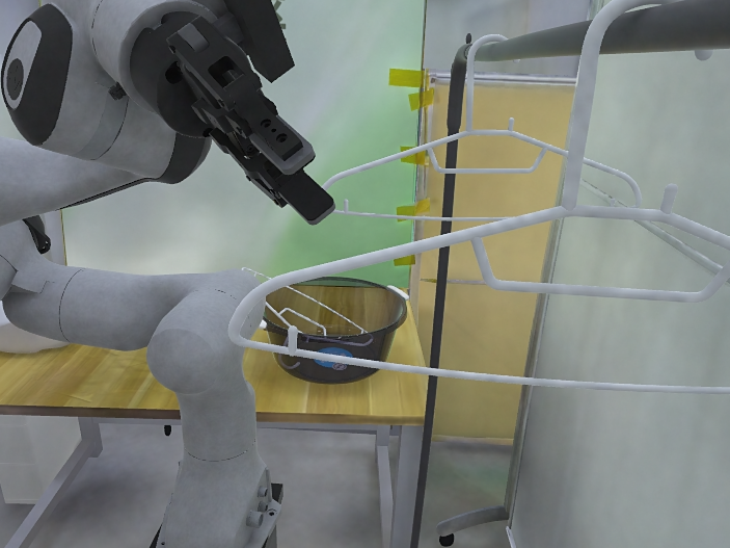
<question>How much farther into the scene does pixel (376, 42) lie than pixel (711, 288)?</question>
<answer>1409 millimetres</answer>
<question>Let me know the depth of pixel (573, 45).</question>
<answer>327 millimetres</answer>
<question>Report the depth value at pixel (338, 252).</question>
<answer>1843 millimetres</answer>
